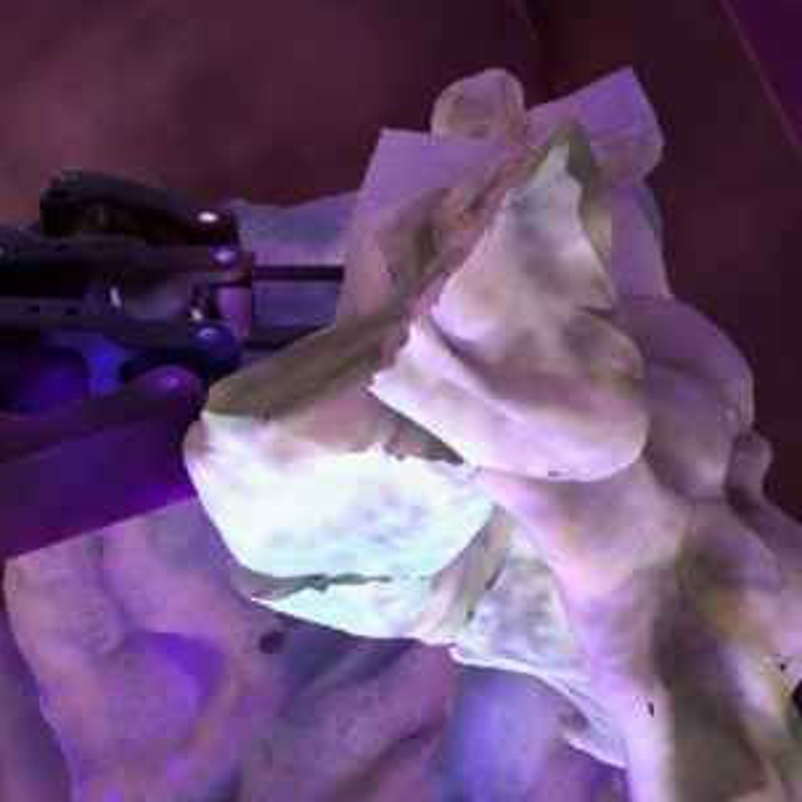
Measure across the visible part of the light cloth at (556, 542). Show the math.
Actual size: about 9.9 cm
Endpoints: (332, 627), (770, 463)
Apparent size = sqrt((770 - 332)^2 + (627 - 463)^2) = 468 px
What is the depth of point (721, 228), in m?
0.620
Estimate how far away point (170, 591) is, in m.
0.616
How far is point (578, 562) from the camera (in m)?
0.210
